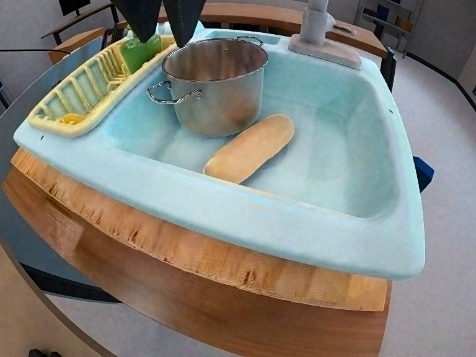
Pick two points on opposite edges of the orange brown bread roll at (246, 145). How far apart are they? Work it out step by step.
True size ≈ 3.1 cm
Endpoints: (238, 135), (261, 164)
Size in pixels = √((261 - 238)² + (164 - 135)²) = 37 px
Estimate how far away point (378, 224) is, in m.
0.09
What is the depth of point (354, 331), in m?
0.13
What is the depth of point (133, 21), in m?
0.09
